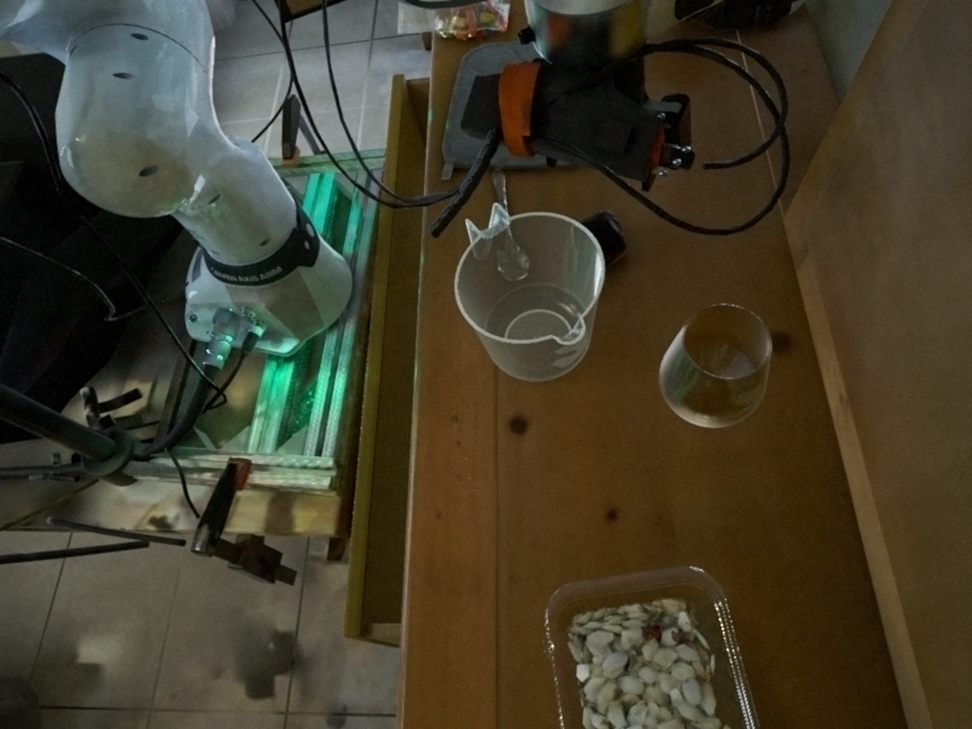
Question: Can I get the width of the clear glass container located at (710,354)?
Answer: 8.4 cm

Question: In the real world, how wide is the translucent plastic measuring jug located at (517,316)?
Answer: 12.7 cm

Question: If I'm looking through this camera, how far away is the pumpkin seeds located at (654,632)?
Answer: 51.1 cm

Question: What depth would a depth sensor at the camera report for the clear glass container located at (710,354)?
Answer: 62.8 cm

